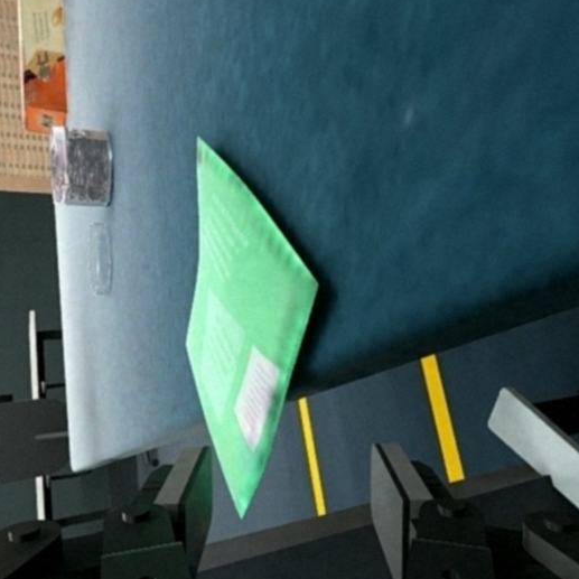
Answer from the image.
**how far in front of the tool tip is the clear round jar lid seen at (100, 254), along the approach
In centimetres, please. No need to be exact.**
Approx. 30 centimetres.

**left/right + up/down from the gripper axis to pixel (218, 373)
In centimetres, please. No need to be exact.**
In the gripper's frame, pointing the fingers straight at pixel (218, 373) calls for a shift of 2 centimetres left and 2 centimetres up.

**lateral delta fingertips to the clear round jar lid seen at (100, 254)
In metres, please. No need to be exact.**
About 0.15 metres left, I think.

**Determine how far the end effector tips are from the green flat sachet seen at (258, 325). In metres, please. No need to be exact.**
That's about 0.04 metres.

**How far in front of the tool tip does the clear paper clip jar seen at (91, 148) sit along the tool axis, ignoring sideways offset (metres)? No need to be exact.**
The clear paper clip jar seen at (91, 148): 0.27 metres.

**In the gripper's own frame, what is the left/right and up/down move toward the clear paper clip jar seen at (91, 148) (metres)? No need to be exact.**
The alignment correction needed for the clear paper clip jar seen at (91, 148) in the gripper's frame is 0.14 metres left and 0.14 metres up.

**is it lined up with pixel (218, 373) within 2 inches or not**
Yes

